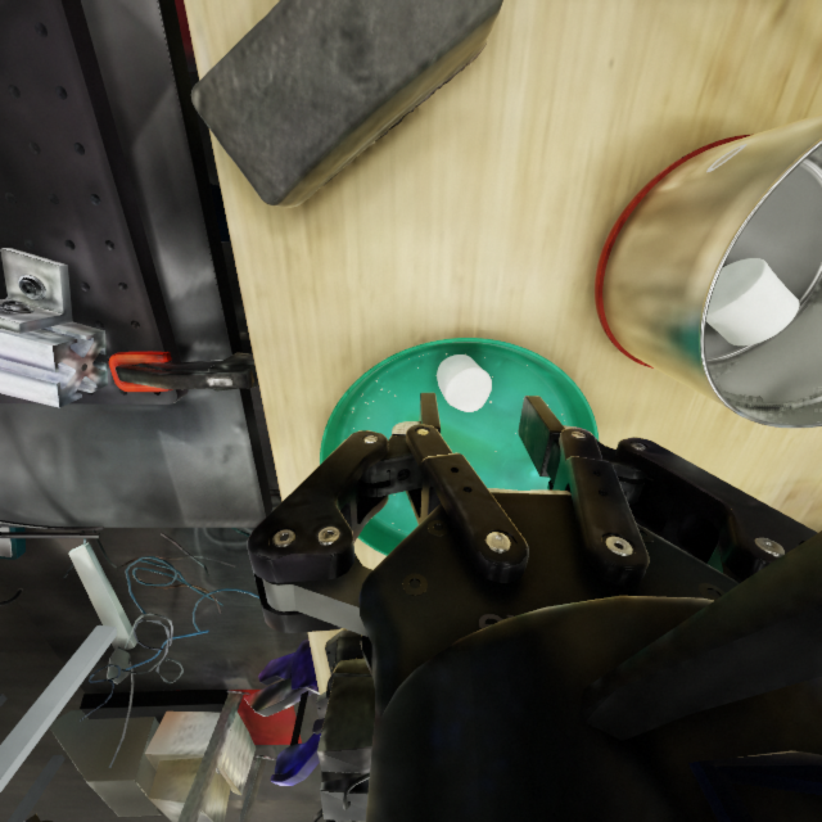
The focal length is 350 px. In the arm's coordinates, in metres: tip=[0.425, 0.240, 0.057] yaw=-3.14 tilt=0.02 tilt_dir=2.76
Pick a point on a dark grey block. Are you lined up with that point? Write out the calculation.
Dark grey block: at (307, 68)
Going straight down, the gripper lands at: (468, 388)
Offset right in the image ≈ -0.078 m
Offset up in the image ≈ 0.134 m
Image right, in the arm's axes = (cos(yaw), sin(yaw)) = (cos(-3.14), sin(-3.14)) = (-1.000, -0.002)
Image up, in the arm's axes = (-sin(yaw), cos(yaw)) = (0.002, -1.000)
Move = offset right · image right + offset up · image up = -0.078 · (-1.000, -0.002) + 0.134 · (0.002, -1.000) = (0.078, -0.134) m
Target = tip + move = (0.425, 0.240) + (0.078, -0.134) = (0.503, 0.106) m
Distance to move = √(0.078² + (-0.134)²) = 0.155 m
Lined up (within 0.02 m)? 0.155 ≥ 0.02, so no
